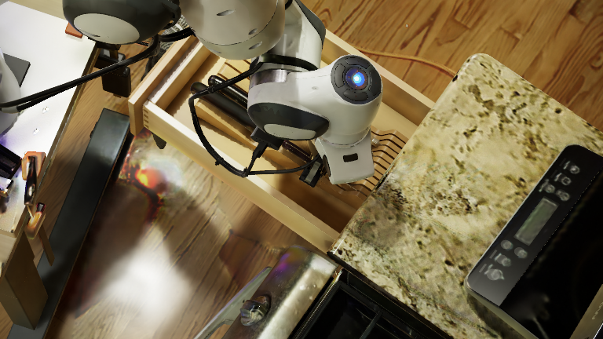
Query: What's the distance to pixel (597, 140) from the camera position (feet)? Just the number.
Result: 5.7
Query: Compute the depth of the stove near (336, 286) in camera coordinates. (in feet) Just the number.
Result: 5.2
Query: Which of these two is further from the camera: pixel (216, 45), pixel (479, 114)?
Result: pixel (479, 114)
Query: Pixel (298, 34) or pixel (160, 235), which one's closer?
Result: pixel (298, 34)
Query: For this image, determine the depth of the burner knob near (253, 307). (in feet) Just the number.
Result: 5.1
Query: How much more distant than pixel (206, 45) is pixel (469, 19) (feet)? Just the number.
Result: 5.2
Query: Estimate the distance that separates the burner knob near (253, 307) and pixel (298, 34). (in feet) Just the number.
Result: 1.3
